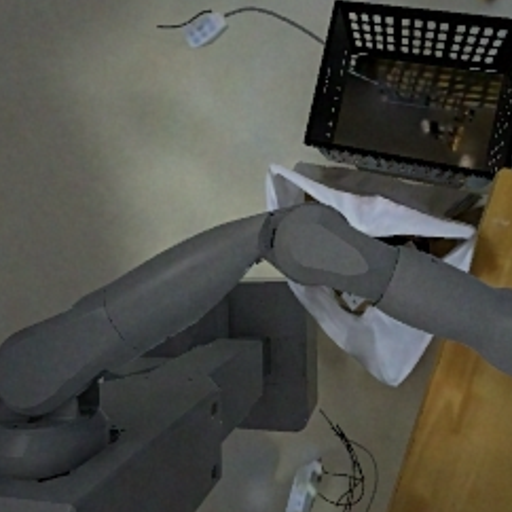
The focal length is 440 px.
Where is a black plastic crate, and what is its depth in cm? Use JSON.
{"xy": [447, 136], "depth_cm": 128.7}
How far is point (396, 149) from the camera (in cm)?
131.6
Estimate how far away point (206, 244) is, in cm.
60.4
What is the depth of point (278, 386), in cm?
148.7
